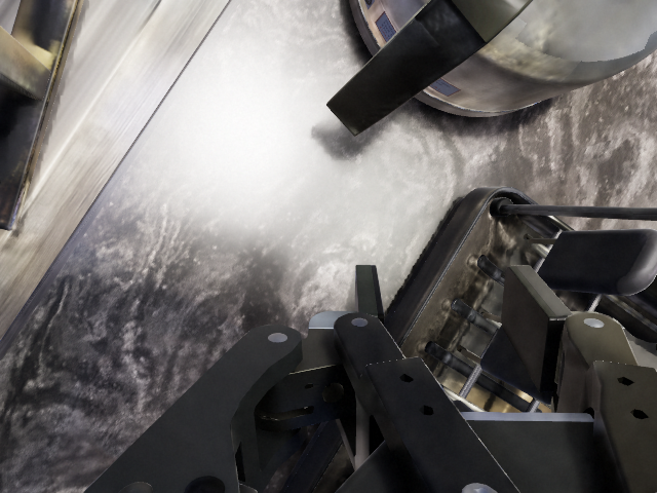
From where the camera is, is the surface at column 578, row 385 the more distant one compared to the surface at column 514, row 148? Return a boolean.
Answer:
False
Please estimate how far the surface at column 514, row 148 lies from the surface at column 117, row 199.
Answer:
25.1 cm
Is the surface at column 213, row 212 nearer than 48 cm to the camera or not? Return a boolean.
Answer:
True
